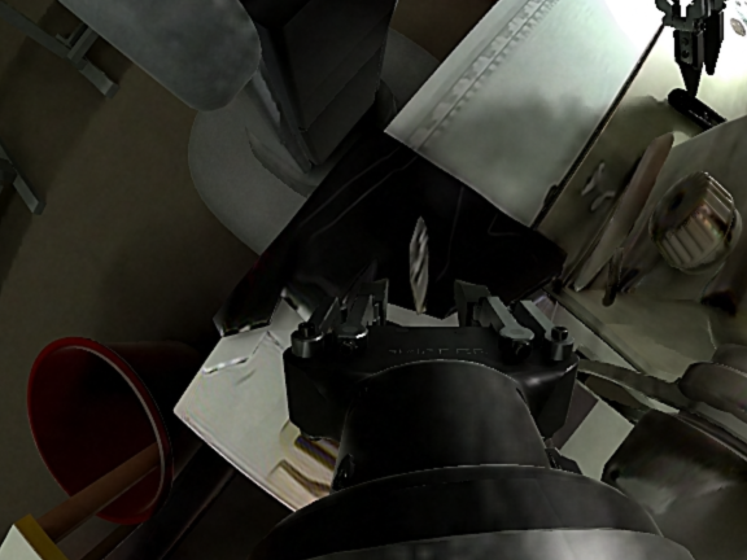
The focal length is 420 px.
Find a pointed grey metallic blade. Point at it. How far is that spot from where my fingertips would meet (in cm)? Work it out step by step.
Where the fingertips would meet: pixel (420, 284), depth: about 23.7 cm
Pointed grey metallic blade: pixel (420, 259), depth: about 25.5 cm
Forward = object depth - fingertip depth = 25.5 - 23.7 = 1.8 cm
Right of the fingertips: about 0.1 cm
Down from the fingertips: about -1.4 cm
Distance = sqrt(forward^2 + right^2 + down^2) = sqrt(1.8^2 + 0.1^2 + (-1.4)^2) = 2.3 cm
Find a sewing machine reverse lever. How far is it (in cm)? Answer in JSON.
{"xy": [652, 162], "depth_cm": 19.5}
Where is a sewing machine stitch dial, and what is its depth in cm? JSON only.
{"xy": [697, 219], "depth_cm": 12.8}
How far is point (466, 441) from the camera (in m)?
0.064
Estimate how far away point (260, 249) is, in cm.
78.6
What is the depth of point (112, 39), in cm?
13.9
